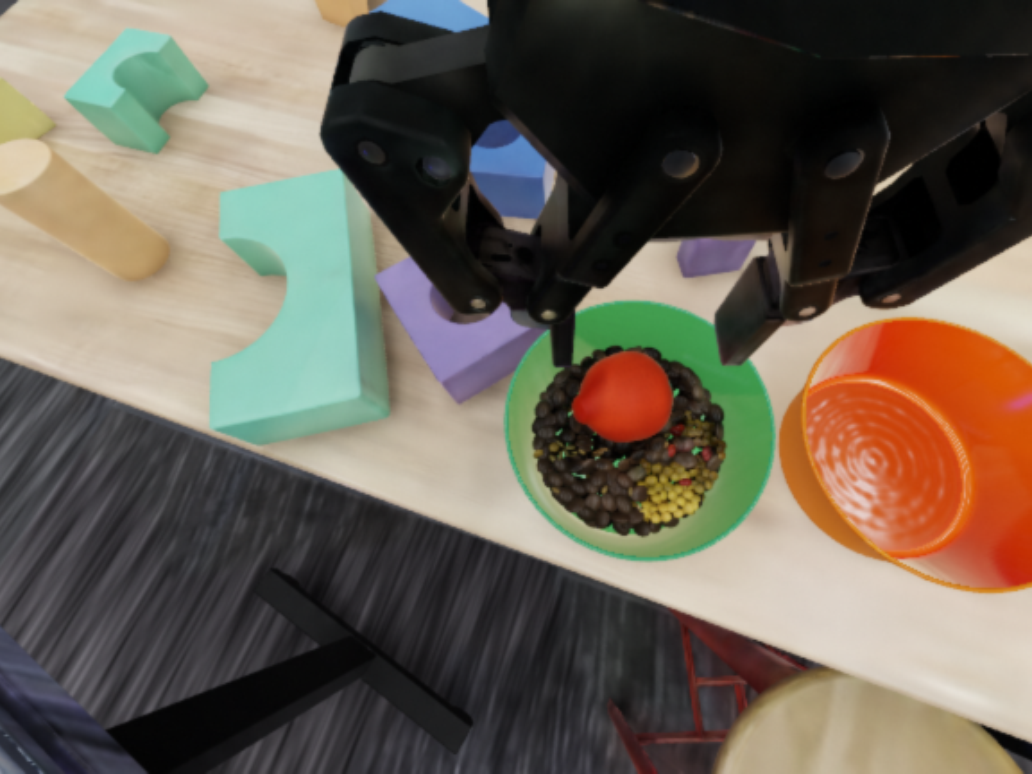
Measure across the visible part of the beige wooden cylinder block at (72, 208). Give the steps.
True span ≈ 3.8 cm
Opposite edges: (54, 238), (90, 181)
Span in the image = √((90 - 54)² + (238 - 181)²) = 67 px
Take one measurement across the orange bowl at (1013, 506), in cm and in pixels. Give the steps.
True span ≈ 11.7 cm
Opposite edges: (901, 567), (991, 337)
Span in the image = √((991 - 901)² + (567 - 337)²) = 247 px
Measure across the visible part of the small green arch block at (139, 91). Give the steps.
True span ≈ 8.4 cm
Opposite edges: (102, 134), (179, 48)
Span in the image = √((179 - 102)² + (134 - 48)²) = 115 px
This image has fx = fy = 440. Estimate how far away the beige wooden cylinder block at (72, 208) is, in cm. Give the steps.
Distance from the camera = focal length × true span / span in the image = 440 × 3.8 / 67 = 25.0 cm
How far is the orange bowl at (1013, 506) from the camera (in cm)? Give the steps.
Distance from the camera = focal length × true span / span in the image = 440 × 11.7 / 247 = 20.8 cm
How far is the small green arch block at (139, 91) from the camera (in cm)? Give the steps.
Distance from the camera = focal length × true span / span in the image = 440 × 8.4 / 115 = 32.1 cm
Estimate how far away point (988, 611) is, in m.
0.213
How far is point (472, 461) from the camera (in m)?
0.245
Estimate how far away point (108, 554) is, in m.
1.171
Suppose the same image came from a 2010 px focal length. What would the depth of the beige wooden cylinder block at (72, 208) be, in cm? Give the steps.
Distance from the camera = focal length × true span / span in the image = 2010 × 3.8 / 67 = 114.0 cm
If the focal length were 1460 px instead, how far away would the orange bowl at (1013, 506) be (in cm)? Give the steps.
Distance from the camera = focal length × true span / span in the image = 1460 × 11.7 / 247 = 69.2 cm
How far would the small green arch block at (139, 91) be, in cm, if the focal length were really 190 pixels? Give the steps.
Distance from the camera = focal length × true span / span in the image = 190 × 8.4 / 115 = 13.9 cm
